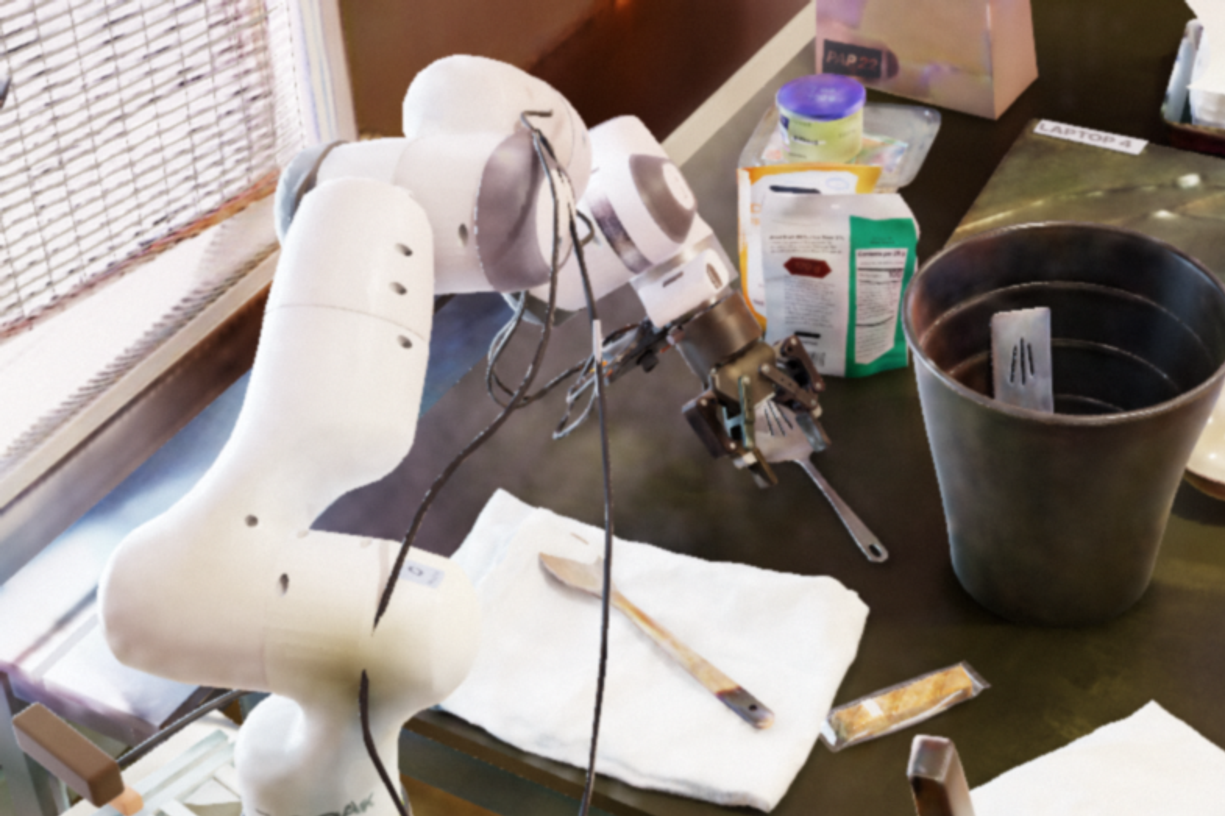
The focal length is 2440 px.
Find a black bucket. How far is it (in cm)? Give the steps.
Position in the image: (1058, 529)
Edges: (1050, 220), (1132, 605)
Size in the image = sqrt((1132 - 1050)^2 + (605 - 220)^2) = 394 px
True size ≈ 33.9 cm
Depth = focal length * true size / size in the image = 2440 * 33.9 / 394 = 209.9 cm
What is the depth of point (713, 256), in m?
2.18
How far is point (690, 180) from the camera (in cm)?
262.9
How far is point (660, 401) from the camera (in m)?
2.35
